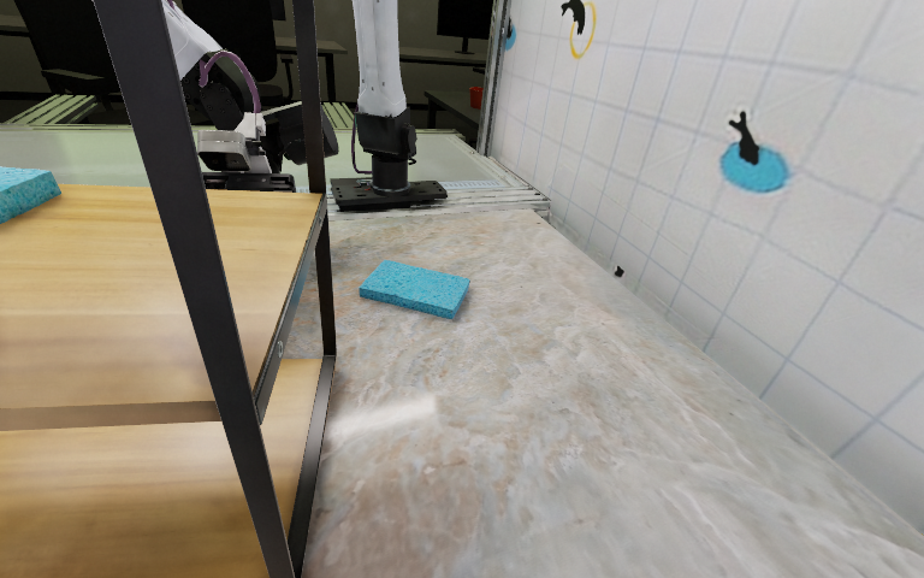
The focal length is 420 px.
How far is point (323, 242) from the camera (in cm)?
33.9
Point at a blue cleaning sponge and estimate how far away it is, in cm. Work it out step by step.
Pixel: (449, 295)
Edge pixels: (368, 276), (462, 299)
Apparent size = √((462 − 368)² + (299 − 276)²) = 97 px
Physical size ≈ 12.3 cm
Distance from the camera = focal length × physical size / apparent size = 420 × 12.3 / 97 = 53.3 cm
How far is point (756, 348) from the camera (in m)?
0.493
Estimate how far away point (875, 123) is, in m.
0.369
